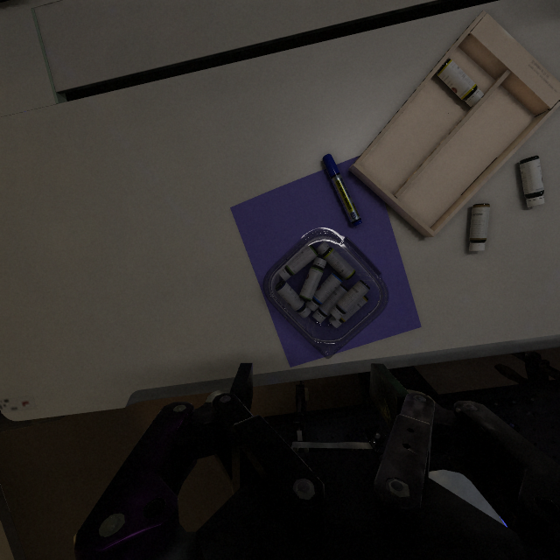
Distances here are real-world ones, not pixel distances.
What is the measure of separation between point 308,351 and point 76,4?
73.4 cm

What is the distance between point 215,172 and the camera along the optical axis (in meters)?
0.495

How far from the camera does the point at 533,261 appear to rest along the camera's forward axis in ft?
1.583

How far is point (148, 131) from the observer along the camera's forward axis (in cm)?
49.1

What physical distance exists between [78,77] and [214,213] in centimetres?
33.6

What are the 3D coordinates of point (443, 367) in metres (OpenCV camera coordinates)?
(0.749, 0.400, 1.257)

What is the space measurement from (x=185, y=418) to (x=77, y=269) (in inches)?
22.26

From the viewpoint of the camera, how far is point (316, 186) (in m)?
0.486

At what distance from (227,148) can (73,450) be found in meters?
1.797

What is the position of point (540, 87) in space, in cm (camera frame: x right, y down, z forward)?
(39.8, -29.5, 41.9)

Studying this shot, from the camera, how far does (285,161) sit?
0.484 meters

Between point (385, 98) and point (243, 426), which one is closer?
point (243, 426)

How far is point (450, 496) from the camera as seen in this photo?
0.081 metres

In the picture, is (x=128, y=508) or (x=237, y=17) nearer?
(x=128, y=508)

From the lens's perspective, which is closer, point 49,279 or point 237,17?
point 237,17

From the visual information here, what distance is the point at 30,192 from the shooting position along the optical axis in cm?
52.2

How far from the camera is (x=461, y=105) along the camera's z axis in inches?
17.78
